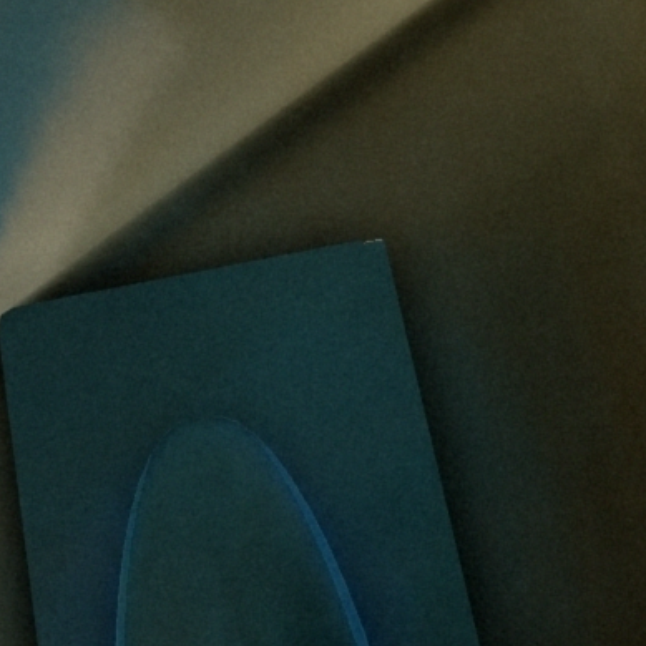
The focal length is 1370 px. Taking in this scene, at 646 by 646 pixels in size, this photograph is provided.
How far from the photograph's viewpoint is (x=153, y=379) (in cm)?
11.5

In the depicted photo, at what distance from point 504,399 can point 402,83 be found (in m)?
0.03

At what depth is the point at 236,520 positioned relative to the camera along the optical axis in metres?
0.11

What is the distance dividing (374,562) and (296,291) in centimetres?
2.4

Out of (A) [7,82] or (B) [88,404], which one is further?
(B) [88,404]

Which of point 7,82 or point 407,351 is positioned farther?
point 407,351

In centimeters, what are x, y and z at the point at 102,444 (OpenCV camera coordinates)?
(-1.8, 1.0, 11.4)

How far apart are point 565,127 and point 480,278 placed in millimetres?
20

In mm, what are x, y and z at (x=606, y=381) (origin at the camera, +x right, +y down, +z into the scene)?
(28, 6, 136)

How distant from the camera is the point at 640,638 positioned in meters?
0.13

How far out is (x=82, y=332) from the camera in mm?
117

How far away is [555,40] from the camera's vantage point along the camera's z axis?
147mm

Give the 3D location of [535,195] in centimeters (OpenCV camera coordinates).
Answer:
(2.2, -1.3, 14.1)

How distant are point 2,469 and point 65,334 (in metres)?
0.02

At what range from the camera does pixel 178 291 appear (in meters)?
0.12

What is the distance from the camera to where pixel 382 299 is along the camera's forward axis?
0.12 meters

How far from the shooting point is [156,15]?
97mm

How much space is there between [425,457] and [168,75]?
3.7 centimetres

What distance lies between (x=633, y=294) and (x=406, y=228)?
2.4 centimetres

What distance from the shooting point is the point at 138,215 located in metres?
0.13
